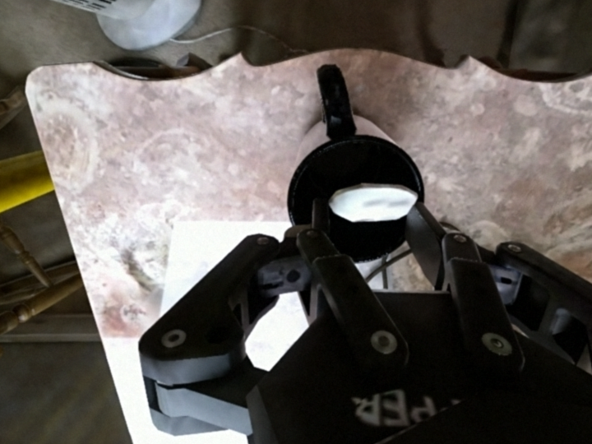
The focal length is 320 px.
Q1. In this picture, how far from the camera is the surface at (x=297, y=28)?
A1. 69.7 centimetres, roughly.

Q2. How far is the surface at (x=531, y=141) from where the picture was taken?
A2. About 25.6 centimetres.

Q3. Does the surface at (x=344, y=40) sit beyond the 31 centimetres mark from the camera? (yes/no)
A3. yes

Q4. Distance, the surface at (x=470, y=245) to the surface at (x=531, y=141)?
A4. Best guess: 21.1 centimetres.

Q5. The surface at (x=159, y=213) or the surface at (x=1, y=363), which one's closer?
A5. The surface at (x=159, y=213) is in front.

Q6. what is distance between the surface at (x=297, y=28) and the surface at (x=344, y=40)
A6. roughly 11.2 centimetres

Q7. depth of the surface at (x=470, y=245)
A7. Approximately 11.7 centimetres.

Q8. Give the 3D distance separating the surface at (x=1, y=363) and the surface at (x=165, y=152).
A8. I'd say 103.6 centimetres.

